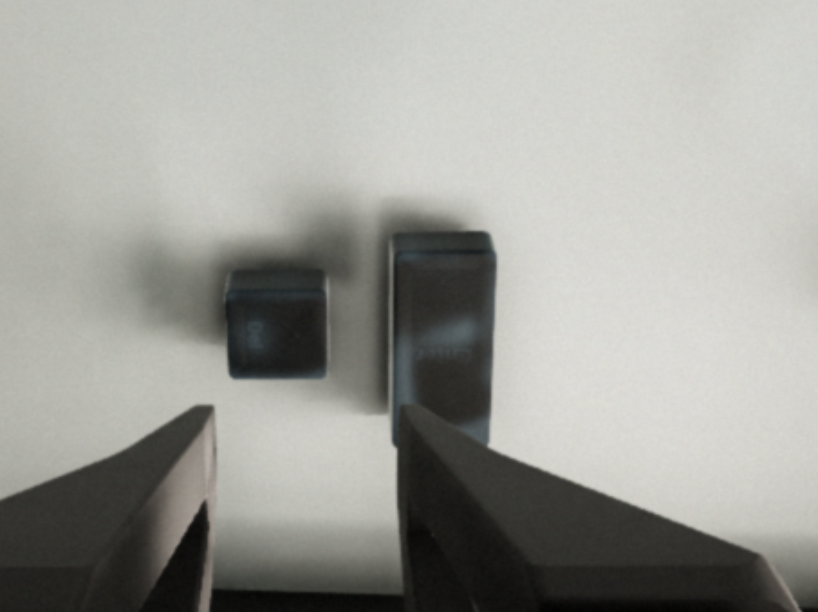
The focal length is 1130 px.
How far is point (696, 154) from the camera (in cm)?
17.3
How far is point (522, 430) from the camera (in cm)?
19.1
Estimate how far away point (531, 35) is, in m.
0.167
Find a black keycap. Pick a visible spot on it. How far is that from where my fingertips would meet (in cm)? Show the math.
Where the fingertips would meet: pixel (307, 445), depth ~ 15.9 cm
Black keycap: pixel (295, 345), depth ~ 17.6 cm
Forward = object depth - fingertip depth = 17.6 - 15.9 = 1.7 cm
Right of the fingertips ~ -0.2 cm
Down from the fingertips ~ -1.2 cm
Total distance = sqrt(forward**2 + right**2 + down**2) = sqrt(1.7**2 + (-0.2)**2 + (-1.2)**2) = 2.1 cm
